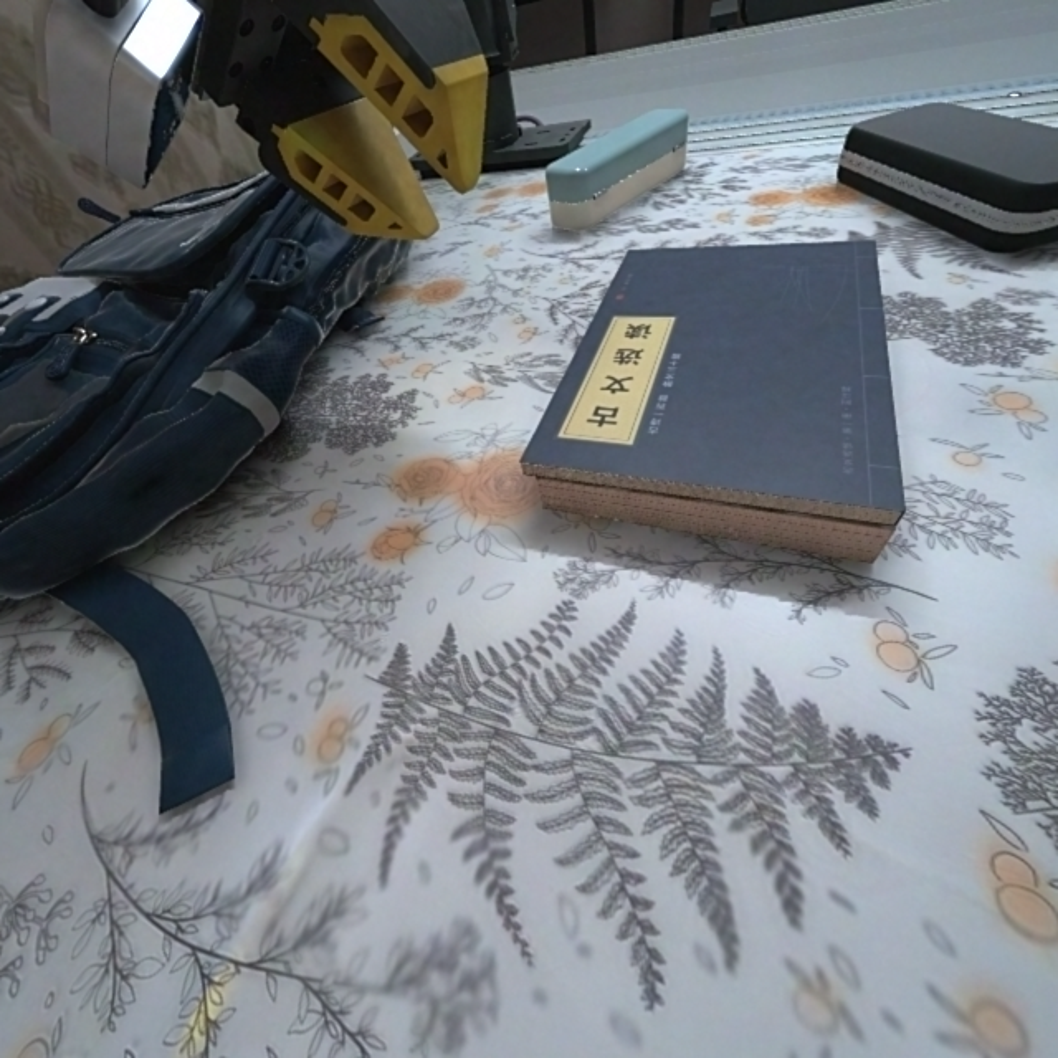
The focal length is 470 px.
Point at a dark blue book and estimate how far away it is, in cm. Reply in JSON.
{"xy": [733, 369], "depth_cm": 19.9}
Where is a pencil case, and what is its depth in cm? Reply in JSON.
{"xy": [625, 177], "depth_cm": 37.9}
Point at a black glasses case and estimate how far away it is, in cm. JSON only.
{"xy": [977, 189], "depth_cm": 25.7}
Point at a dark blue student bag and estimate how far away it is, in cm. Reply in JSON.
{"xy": [240, 301], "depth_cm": 28.0}
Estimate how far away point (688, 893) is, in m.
0.118
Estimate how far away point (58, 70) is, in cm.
12.2
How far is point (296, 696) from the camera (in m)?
0.170
